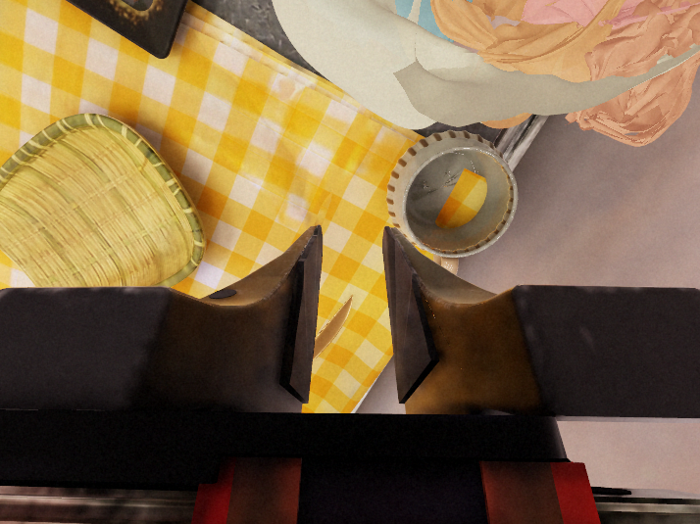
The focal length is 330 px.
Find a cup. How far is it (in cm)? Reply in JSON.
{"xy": [445, 159], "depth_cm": 30.2}
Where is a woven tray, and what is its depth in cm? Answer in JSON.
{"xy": [118, 217], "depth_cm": 33.5}
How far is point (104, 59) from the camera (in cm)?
28.5
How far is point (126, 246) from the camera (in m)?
0.35
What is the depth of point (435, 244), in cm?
30.5
